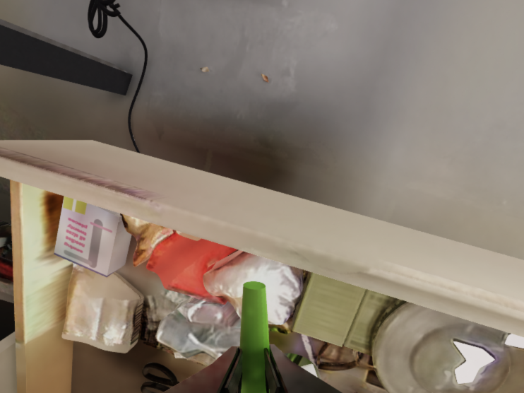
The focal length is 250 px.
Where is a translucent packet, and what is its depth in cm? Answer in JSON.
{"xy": [111, 303], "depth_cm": 31.3}
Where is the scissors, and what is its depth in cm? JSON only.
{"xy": [159, 382], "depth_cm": 34.5}
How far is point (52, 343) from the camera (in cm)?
32.7
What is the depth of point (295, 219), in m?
0.224
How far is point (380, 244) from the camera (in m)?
0.216
